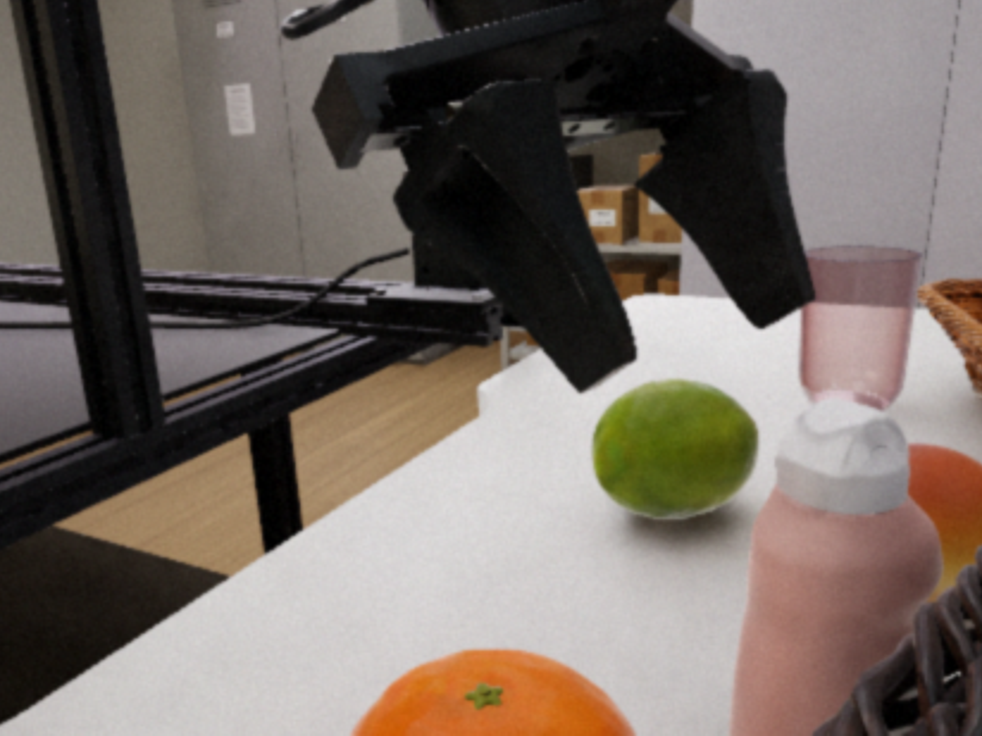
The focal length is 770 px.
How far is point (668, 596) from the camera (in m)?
0.308
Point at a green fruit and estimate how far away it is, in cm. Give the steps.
Position in the image: (661, 432)
Edges: (591, 448), (757, 448)
Apparent size = 757 − 591 = 166 px
True size ≈ 7.7 cm
Distance from the camera = focal length × true size ÷ apparent size = 770 × 7.7 ÷ 166 = 35.7 cm
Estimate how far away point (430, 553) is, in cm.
34.8
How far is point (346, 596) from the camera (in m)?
0.317
